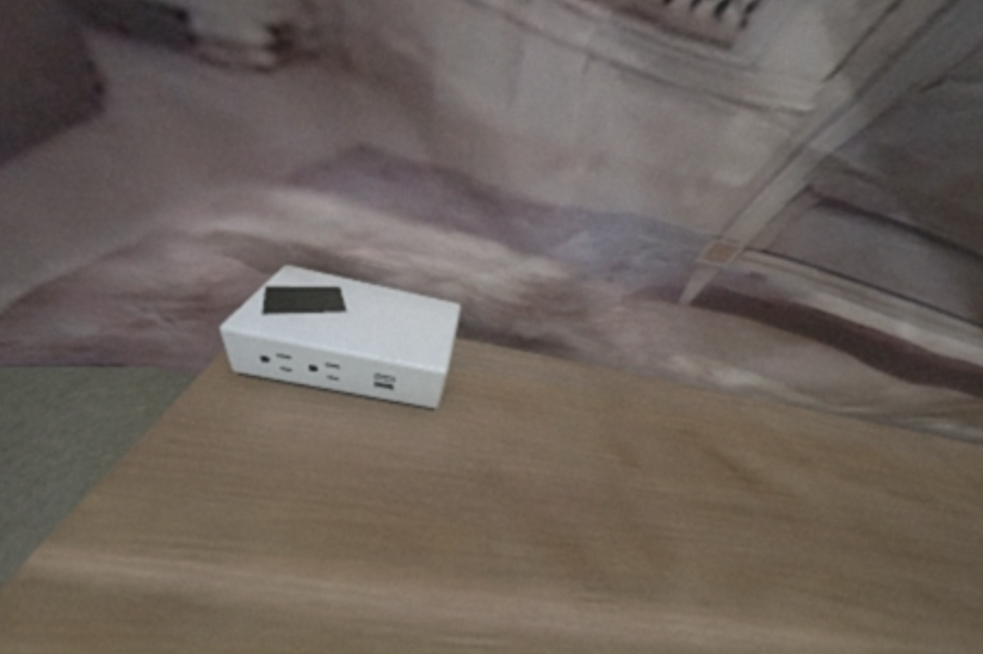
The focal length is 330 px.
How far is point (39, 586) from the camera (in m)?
0.136
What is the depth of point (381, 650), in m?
0.146
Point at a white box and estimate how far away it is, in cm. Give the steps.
Position in the image: (288, 322)
Endpoints: (233, 314), (451, 357)
Apparent span = sqrt((451 - 233)^2 + (357 - 314)^2) = 222 px
Real span: about 13.8 cm
Distance from the camera = focal length * real span / apparent span = 330 * 13.8 / 222 = 20.5 cm
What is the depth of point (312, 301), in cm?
22.7
